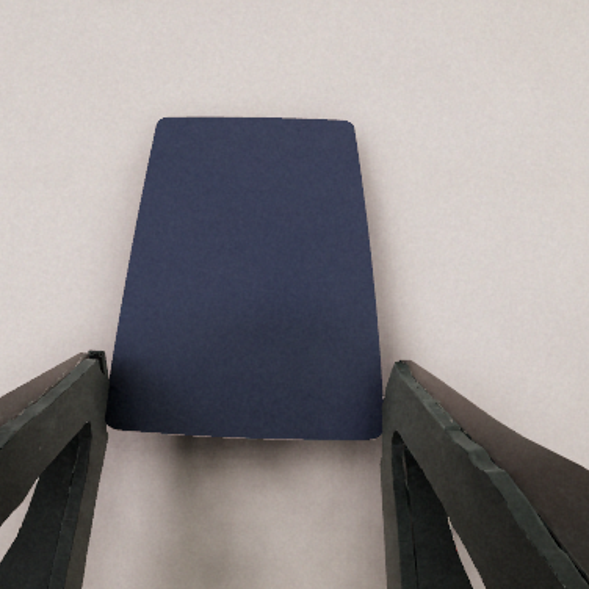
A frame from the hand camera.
Input: How far are the dark navy card near x=216, y=289 and the spot at pixel x=536, y=284 from each other? In centimetres, please. Leave out the unit.
Output: 8.4
Input: What is the distance between the camera and the spot at pixel x=257, y=420? In centimetres, please. Leave out the unit.
Output: 9.9
Input: Quick one: depth of the spot at pixel x=378, y=118? In centimetres, please. Leave out the unit.
Output: 14.5
Input: Who is nearer to the camera, the spot at pixel x=365, y=68 or the spot at pixel x=221, y=262?
Output: spot at pixel x=221, y=262
Input: The spot at pixel x=79, y=387 and the dark navy card near x=216, y=289: which one is nearer to the camera?
Output: spot at pixel x=79, y=387
Input: The spot at pixel x=536, y=284 is how far from the camera? In centimetres, please. Leave out the unit.
Output: 13.4
